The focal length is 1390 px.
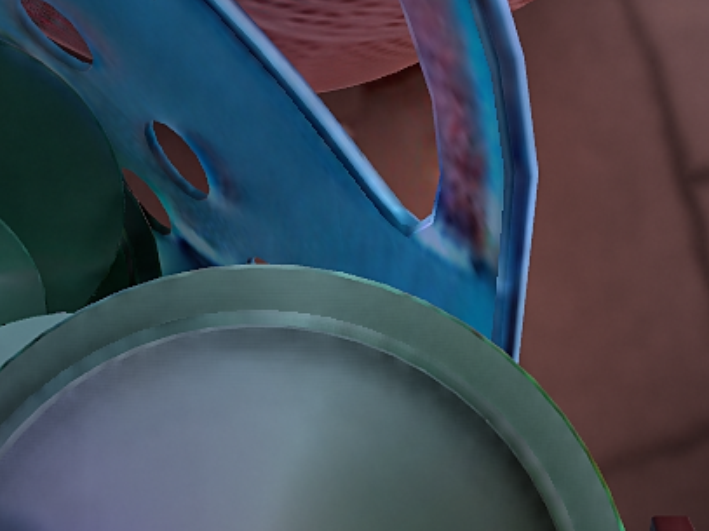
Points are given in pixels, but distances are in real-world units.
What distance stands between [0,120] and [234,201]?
53 millimetres

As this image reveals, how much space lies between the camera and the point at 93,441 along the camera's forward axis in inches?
5.56

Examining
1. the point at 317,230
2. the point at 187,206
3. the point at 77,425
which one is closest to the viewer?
the point at 77,425

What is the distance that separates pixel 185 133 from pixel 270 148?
0.029 meters

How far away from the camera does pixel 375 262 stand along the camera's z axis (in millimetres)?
248

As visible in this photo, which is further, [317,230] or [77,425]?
[317,230]

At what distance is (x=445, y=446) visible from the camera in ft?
0.459

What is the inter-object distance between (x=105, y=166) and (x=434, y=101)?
11.6 cm

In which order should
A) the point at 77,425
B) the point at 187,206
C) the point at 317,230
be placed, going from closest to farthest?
the point at 77,425, the point at 317,230, the point at 187,206

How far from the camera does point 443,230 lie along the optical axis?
0.723 ft

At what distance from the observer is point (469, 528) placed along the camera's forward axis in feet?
0.456

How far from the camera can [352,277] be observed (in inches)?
5.62

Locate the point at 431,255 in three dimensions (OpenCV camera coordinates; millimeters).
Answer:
(13, -2, 228)

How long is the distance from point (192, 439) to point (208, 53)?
0.124 meters

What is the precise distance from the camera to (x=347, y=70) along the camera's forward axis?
20.40 inches

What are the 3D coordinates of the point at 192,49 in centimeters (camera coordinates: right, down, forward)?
(-2.9, -3.9, 25.5)

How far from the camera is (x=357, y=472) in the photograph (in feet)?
0.460

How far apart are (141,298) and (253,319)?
0.041 ft

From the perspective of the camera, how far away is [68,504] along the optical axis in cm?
14.1

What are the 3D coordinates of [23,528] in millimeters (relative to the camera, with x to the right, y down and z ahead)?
(-33, 27, 140)

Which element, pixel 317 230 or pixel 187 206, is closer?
pixel 317 230

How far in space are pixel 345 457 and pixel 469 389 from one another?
0.58 inches
